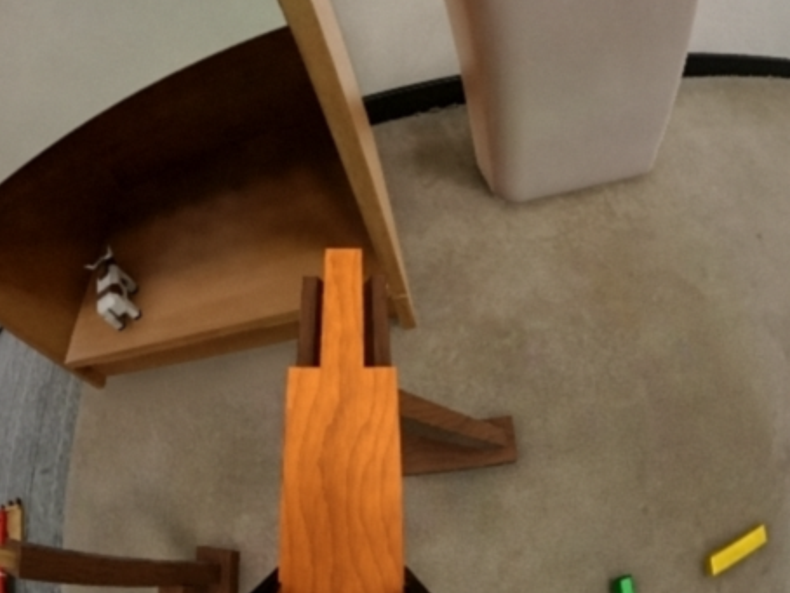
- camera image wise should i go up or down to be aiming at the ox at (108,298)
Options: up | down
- up
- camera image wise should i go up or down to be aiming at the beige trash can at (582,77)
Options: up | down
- up
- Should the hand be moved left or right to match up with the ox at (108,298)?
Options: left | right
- left
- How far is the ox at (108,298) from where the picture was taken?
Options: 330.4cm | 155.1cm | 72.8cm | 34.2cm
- 34.2cm
